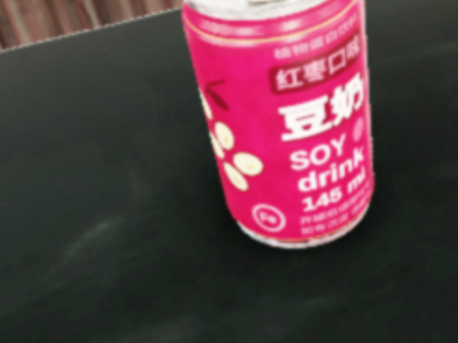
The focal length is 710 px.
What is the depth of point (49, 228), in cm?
26.8
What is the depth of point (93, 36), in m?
0.38
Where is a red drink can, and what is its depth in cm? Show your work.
Position in the image: (280, 121)
Opposite edges: (200, 96), (368, 84)
Size in pixels = sqrt((368 - 200)^2 + (96 - 84)^2) = 168 px
Physical size ≈ 5.0 cm
Distance = focal length * physical size / size in pixels = 710 * 5.0 / 168 = 21.1 cm
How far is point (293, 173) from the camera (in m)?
0.21
